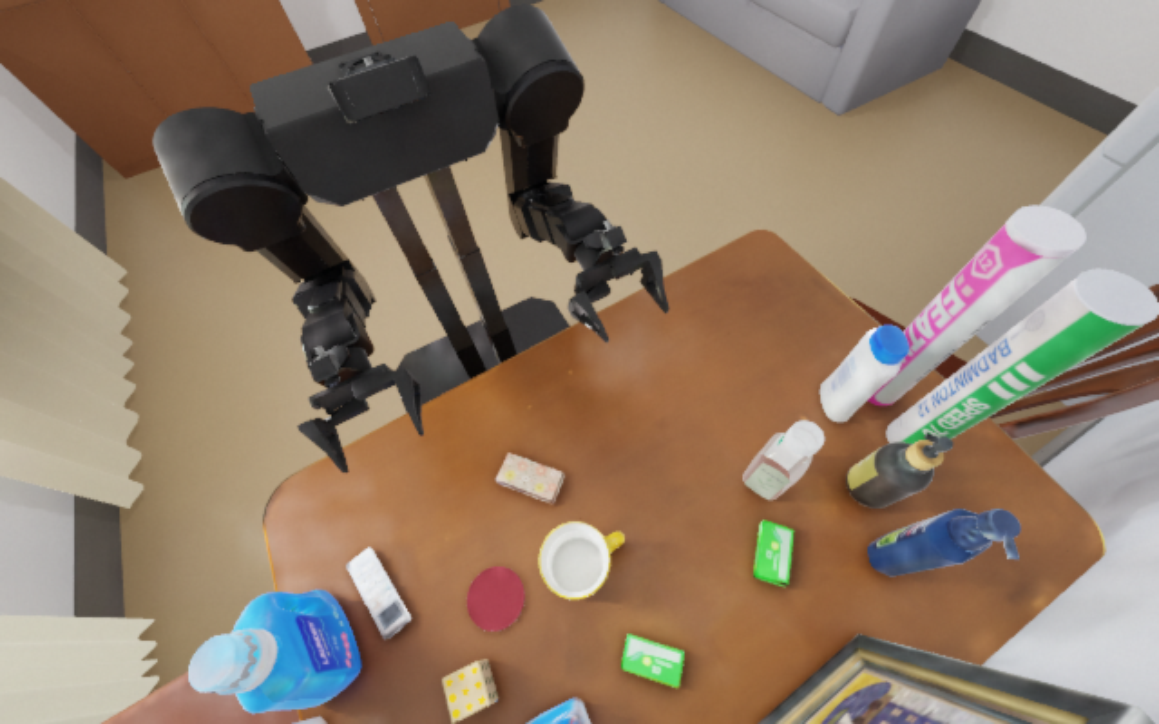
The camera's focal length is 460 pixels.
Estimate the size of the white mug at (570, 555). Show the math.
Real span: about 10.2 cm
Endpoints: (543, 542), (608, 573)
Apparent span = sqrt((608 - 543)^2 + (573 - 542)^2) = 72 px
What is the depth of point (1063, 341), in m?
0.493
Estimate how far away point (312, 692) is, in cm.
58.5
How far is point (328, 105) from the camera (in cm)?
51.5
